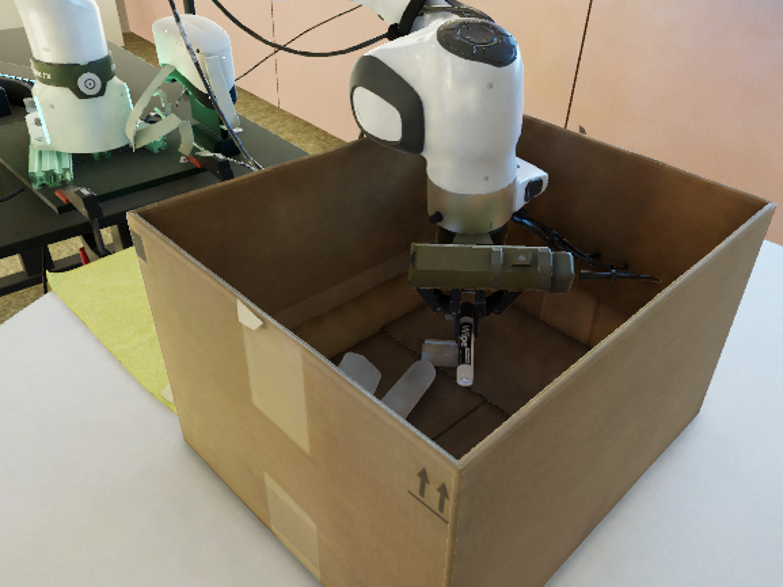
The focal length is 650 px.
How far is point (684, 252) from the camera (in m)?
0.684
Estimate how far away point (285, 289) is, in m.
0.674
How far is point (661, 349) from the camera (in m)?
0.522
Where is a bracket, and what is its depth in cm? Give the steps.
Location: (448, 357)
Endpoints: (422, 353), (456, 353)
Size in pixels = 456 - 422 = 34 px
Physical size: about 4.2 cm
Distance = focal length * physical size / size in pixels = 650 * 4.2 / 34 = 80.3 cm
